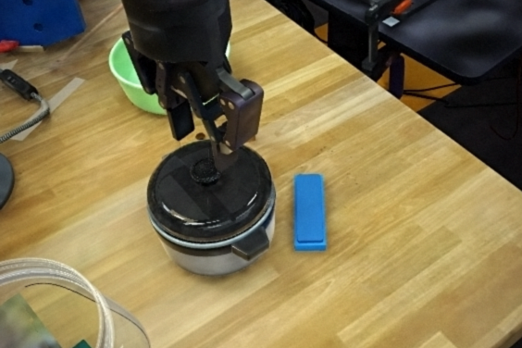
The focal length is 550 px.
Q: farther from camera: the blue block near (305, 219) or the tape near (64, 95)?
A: the tape
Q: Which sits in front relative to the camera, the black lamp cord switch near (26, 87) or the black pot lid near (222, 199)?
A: the black pot lid
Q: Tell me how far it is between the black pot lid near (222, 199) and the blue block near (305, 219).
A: 4.0 in
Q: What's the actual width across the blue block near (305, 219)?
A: 1.3 in
